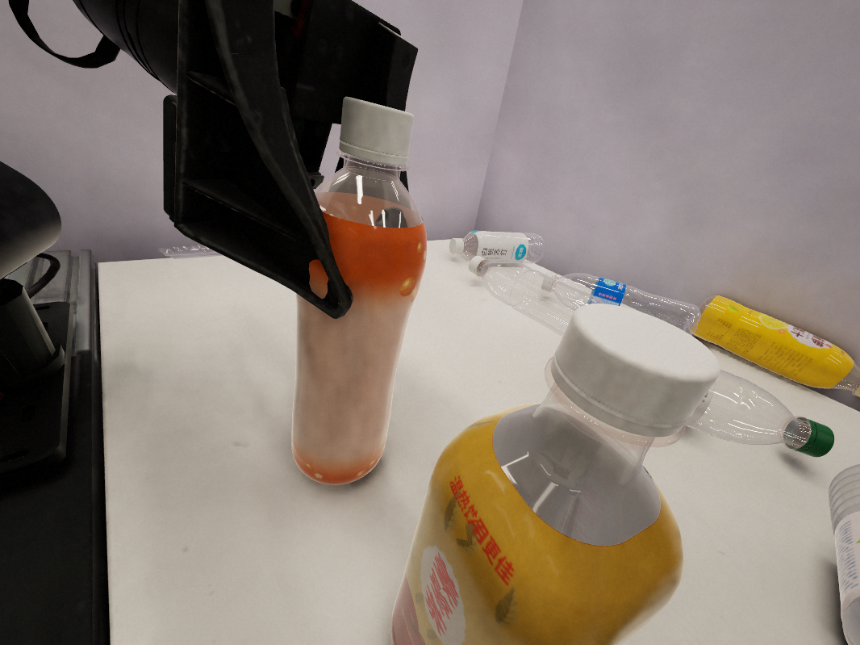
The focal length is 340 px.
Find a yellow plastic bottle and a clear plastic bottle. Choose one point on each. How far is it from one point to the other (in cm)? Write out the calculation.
Yellow plastic bottle: at (763, 342), depth ~ 46.9 cm
Clear plastic bottle: at (556, 298), depth ~ 44.1 cm
Difference across the image ~ 30.6 cm
Depth difference = 46.9 - 44.1 = 2.8 cm
Total distance = sqrt(difference across the image**2 + depth difference**2) = sqrt(30.6**2 + 2.8**2) = 30.7 cm
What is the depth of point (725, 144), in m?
0.499
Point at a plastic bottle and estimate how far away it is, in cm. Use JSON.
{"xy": [362, 241], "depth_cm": 13.9}
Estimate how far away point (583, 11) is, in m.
0.603
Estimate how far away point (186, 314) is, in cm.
35.9
